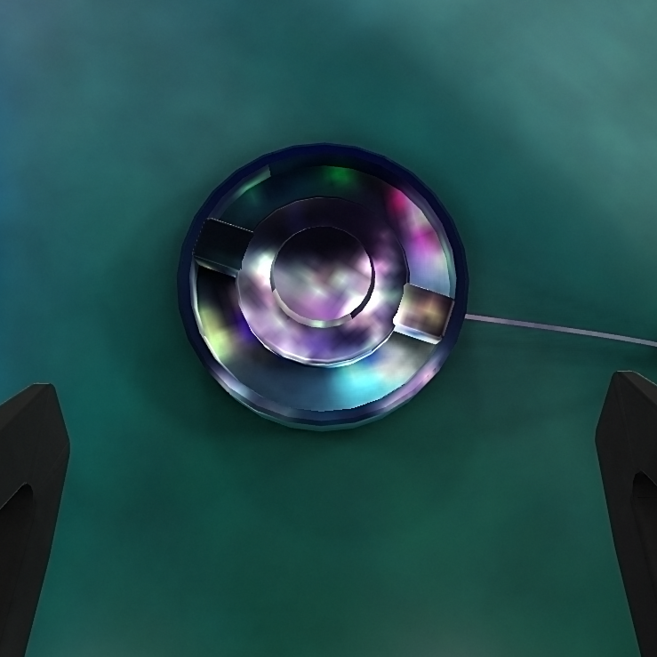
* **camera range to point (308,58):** 20 centimeters
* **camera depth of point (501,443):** 18 centimeters
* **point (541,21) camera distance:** 20 centimeters
